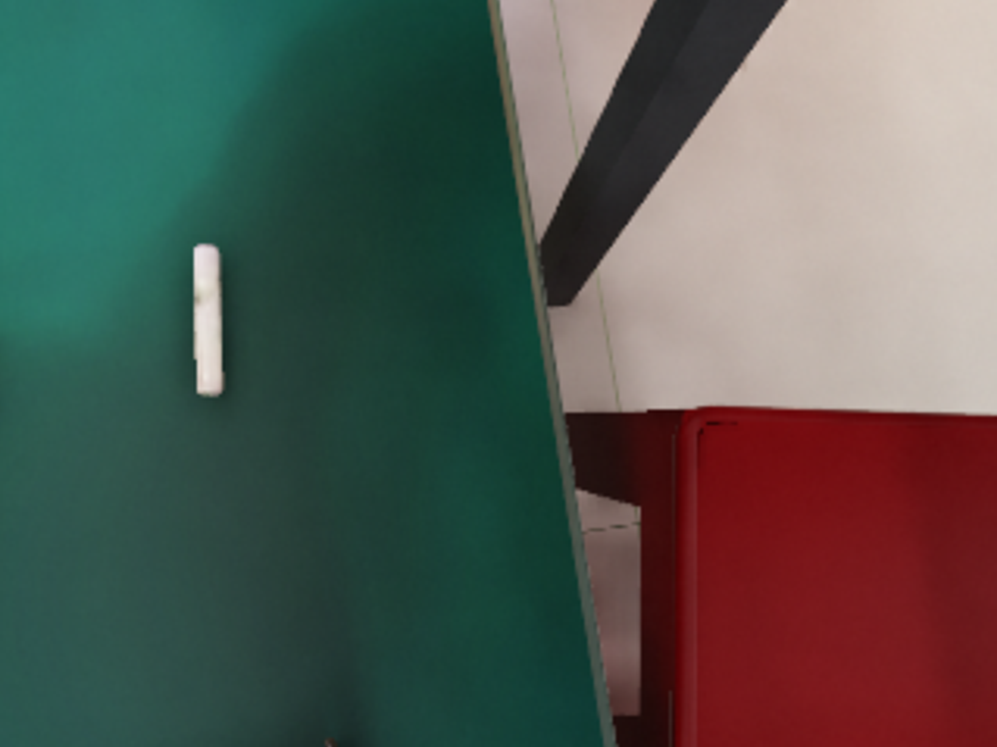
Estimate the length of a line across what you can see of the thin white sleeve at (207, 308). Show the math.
Physical size ≈ 3.3 cm
Edges: (207, 243), (207, 393)
Apparent size = 393 - 243 = 150 px
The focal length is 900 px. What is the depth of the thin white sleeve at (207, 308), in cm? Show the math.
Distance = focal length · physical size / apparent size = 900 · 3.3 / 150 = 19.8 cm
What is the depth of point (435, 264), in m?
0.21
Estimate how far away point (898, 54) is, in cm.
101.7
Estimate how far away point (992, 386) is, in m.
0.99
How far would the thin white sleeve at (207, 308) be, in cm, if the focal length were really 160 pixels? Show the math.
Distance = focal length · physical size / apparent size = 160 · 3.3 / 150 = 3.5 cm
